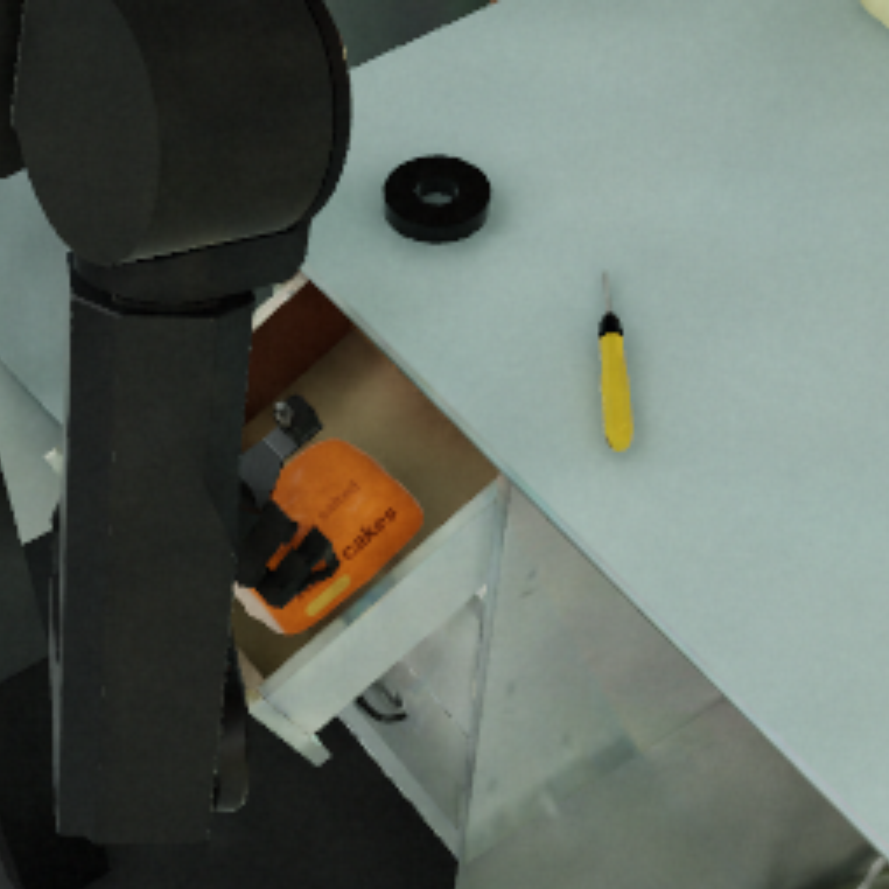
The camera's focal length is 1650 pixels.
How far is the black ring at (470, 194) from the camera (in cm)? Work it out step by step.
Physical span ≈ 8.0 cm
Opposite edges: (382, 199), (489, 199)
Span in the image = 489 - 382 = 107 px
Distance = focal length * physical span / span in the image = 1650 * 8.0 / 107 = 123.4 cm
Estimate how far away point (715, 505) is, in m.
1.081
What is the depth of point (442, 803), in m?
1.698
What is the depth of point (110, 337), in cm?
74.5
